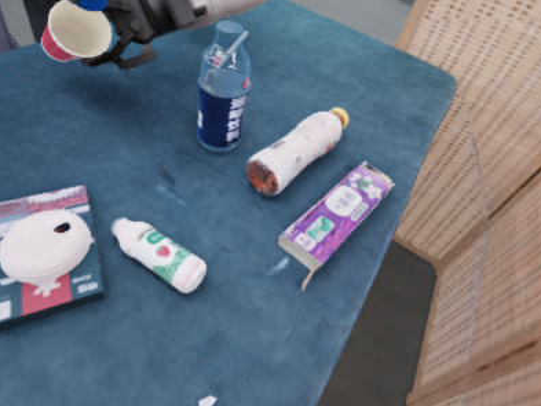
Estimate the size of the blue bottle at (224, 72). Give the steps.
Actual size ≈ 19.2 cm
Edge pixels: (222, 151), (226, 20)
Apparent size = sqrt((226 - 222)^2 + (151 - 20)^2) = 131 px
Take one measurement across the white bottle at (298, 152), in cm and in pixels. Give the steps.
Actual size ≈ 5.5 cm
Edge pixels: (286, 134), (307, 165)
Apparent size = sqrt((307 - 286)^2 + (165 - 134)^2) = 37 px
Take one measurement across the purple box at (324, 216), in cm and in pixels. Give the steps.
Actual size ≈ 5.9 cm
Edge pixels: (313, 206), (347, 236)
Apparent size = sqrt((347 - 313)^2 + (236 - 206)^2) = 45 px
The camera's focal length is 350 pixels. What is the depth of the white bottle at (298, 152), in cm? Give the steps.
Distance from the camera = focal length * actual size / apparent size = 350 * 5.5 / 37 = 52.0 cm
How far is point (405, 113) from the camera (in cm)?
75.1
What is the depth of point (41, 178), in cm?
46.0
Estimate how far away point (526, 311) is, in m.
0.721
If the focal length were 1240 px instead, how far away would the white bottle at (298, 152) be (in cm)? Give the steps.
Distance from the camera = focal length * actual size / apparent size = 1240 * 5.5 / 37 = 184.3 cm
